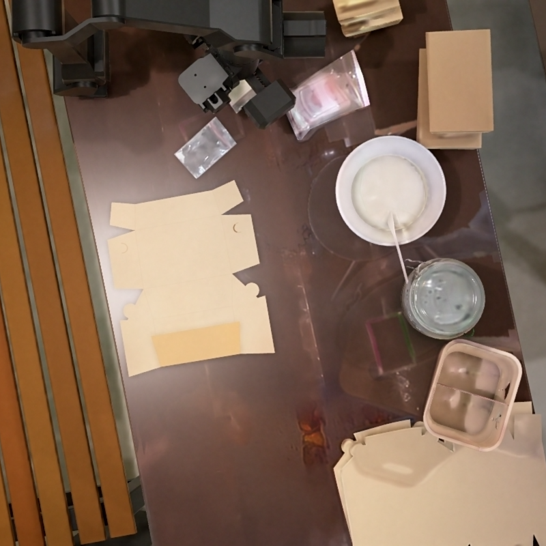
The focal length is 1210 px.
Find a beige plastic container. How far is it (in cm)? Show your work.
Pixel: (452, 403)
Endpoints: (458, 444), (487, 346)
Apparent span = √((487 − 458)² + (444 − 346)²) = 102 px
Physical span ≈ 12.8 cm
Distance = focal length × physical span / apparent span = 1210 × 12.8 / 102 = 151.8 cm
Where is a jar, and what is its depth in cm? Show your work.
Pixel: (449, 299)
Endpoints: (400, 298), (485, 298)
Apparent span = 485 − 400 = 85 px
Physical span ≈ 11.3 cm
Distance = focal length × physical span / apparent span = 1210 × 11.3 / 85 = 160.9 cm
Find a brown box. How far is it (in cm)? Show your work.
Pixel: (467, 112)
Endpoints: (457, 30), (462, 132)
Apparent span = √((462 − 457)² + (132 − 30)²) = 102 px
Physical span ≈ 13.3 cm
Distance = focal length × physical span / apparent span = 1210 × 13.3 / 102 = 157.8 cm
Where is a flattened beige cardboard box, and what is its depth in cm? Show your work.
Pixel: (170, 258)
Endpoints: (174, 197), (201, 360)
Apparent span = √((201 − 174)² + (360 − 197)²) = 165 px
Physical span ≈ 23.2 cm
Distance = focal length × physical span / apparent span = 1210 × 23.2 / 165 = 170.1 cm
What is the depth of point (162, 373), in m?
1.70
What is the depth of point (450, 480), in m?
1.64
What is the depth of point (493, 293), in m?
1.65
